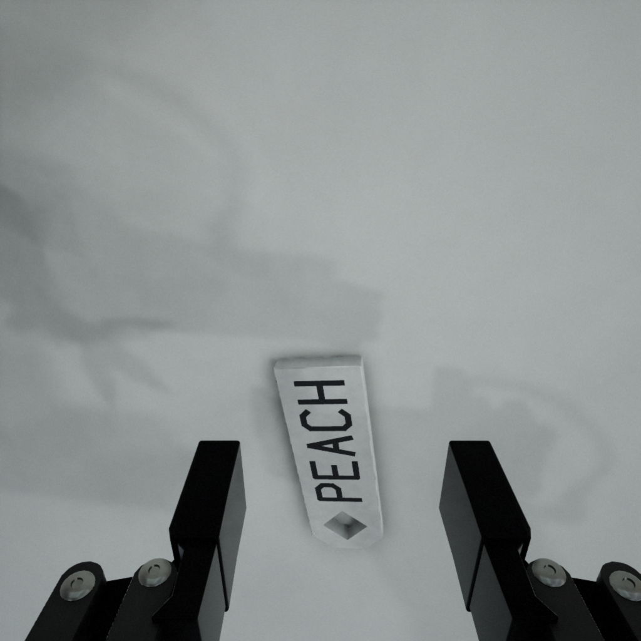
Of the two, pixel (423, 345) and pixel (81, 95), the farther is pixel (423, 345).
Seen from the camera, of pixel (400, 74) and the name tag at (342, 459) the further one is the name tag at (342, 459).
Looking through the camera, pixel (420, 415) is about 6.2 inches away.
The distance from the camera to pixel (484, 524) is 3.0 inches.
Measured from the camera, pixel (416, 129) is 4.5 inches away.
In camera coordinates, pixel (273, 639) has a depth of 9.6 inches.
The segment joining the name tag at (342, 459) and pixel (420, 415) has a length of 1.2 inches.
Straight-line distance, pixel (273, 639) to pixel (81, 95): 9.5 inches.
